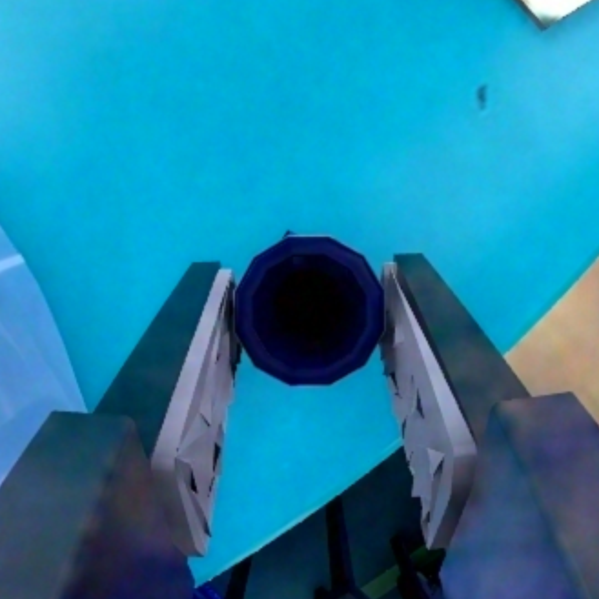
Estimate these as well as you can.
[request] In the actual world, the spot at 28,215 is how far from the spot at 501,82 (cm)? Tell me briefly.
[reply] roughly 15.3 centimeters
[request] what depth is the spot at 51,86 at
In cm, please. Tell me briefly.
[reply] Approximately 12.6 centimeters.
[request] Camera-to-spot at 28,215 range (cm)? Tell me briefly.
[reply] Approximately 12.7 centimeters.
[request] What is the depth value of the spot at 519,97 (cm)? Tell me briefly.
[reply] Depth: 12.4 centimeters.
